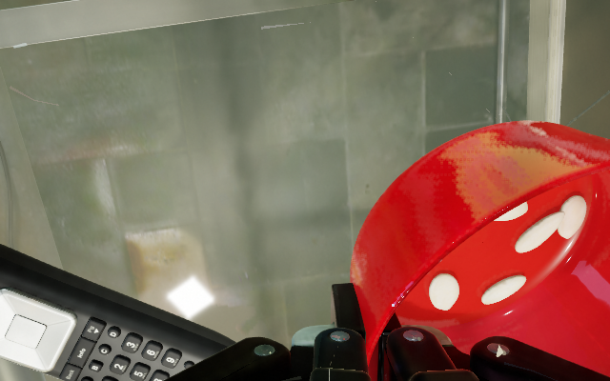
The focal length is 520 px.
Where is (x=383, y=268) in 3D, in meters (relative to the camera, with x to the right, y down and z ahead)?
(0.021, 0.021, 0.139)

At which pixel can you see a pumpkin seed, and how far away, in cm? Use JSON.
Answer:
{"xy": [445, 300], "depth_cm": 20.0}

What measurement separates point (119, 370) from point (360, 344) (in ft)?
0.523

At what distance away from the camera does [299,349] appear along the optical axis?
0.131 meters

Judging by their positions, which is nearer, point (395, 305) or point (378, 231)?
point (395, 305)

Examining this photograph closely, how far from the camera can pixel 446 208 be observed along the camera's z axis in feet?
0.427

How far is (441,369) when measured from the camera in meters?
0.109

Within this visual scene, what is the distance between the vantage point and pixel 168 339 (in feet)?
0.783

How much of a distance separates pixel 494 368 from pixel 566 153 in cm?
5.4

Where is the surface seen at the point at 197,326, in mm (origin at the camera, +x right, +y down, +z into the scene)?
(-52, 66, 253)

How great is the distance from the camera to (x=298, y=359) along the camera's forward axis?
0.412 feet

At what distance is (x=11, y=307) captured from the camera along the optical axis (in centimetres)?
22.1

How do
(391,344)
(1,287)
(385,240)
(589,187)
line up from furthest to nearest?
(1,287) > (589,187) > (385,240) > (391,344)

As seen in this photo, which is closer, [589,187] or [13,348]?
[589,187]

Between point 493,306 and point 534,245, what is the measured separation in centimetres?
3.5

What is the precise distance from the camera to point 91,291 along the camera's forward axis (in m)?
0.235

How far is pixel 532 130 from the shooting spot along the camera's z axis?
147 mm

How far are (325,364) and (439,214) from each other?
4.7cm
